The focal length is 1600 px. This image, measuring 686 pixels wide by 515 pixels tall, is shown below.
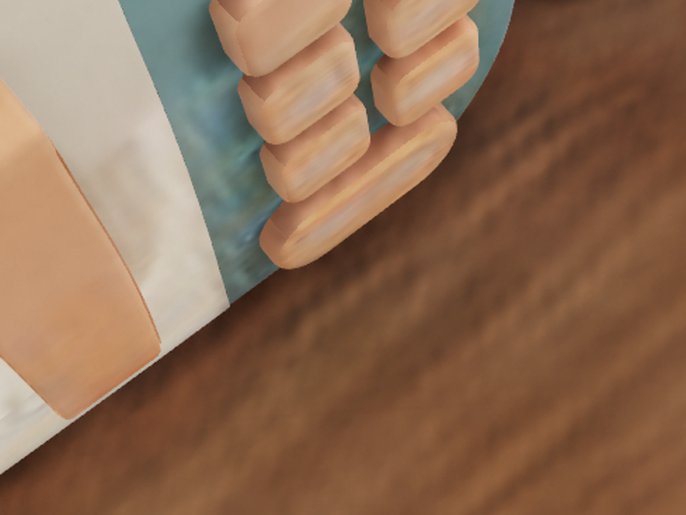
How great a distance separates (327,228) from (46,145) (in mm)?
102

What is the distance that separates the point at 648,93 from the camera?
30.3cm

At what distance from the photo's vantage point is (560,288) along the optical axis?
0.291 meters

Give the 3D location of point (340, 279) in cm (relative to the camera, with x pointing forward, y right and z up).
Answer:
(29.4, 0.0, -0.4)

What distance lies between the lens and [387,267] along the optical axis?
0.967 feet

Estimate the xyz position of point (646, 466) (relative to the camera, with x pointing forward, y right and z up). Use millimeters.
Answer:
(279, 54, -37)

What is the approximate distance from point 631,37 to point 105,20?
148mm

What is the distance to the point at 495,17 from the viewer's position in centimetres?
25.6

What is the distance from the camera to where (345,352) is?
11.40 inches

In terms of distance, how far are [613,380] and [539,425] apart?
0.052ft

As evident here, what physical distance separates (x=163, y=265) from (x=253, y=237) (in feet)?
0.066

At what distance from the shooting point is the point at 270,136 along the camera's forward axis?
226 mm

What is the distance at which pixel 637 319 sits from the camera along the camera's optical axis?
28.8 cm

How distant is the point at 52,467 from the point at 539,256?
0.314ft

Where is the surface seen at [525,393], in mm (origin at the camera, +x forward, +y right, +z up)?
(285, 33, -24)

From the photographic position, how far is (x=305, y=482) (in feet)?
0.925

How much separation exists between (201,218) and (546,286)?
0.076m

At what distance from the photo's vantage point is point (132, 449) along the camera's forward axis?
0.286 meters
